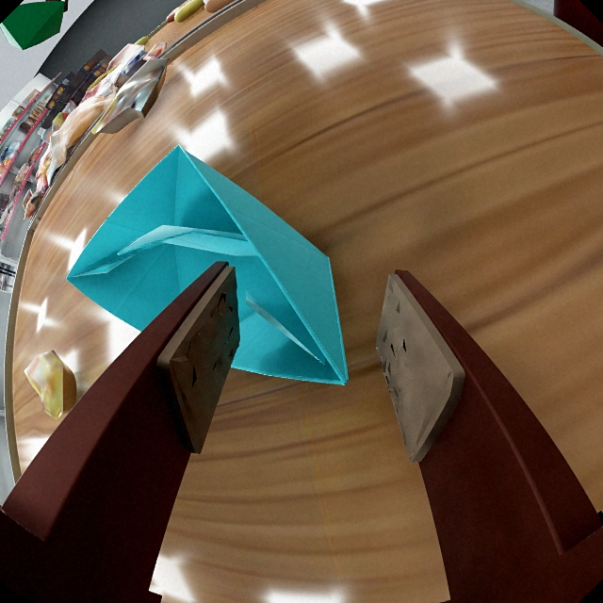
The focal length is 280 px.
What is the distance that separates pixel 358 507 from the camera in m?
0.090

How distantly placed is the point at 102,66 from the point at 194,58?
26.96 inches

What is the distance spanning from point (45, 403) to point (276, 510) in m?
0.216

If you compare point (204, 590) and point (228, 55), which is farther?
point (228, 55)

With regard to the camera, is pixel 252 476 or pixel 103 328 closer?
pixel 252 476

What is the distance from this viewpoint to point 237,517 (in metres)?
0.110

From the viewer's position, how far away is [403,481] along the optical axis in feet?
0.284

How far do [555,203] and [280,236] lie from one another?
11.9 centimetres

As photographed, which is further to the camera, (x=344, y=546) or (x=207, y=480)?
(x=207, y=480)

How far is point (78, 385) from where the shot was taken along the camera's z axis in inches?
8.07

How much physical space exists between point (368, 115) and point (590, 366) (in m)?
0.163

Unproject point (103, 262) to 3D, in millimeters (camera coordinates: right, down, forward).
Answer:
(-124, -24, 146)

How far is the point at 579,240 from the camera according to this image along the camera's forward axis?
74 millimetres

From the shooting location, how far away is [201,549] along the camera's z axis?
0.113 meters

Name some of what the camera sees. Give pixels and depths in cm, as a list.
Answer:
- large peach snack bag (85, 116): 42.5 cm
- silvery snack bag (117, 117): 27.3 cm
- small pale yellow wrapper (59, 380): 16.9 cm

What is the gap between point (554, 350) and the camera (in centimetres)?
7.4

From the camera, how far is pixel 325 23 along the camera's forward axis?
0.186 meters

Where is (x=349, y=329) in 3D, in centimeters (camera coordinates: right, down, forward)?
(1.9, 1.1, 11.1)
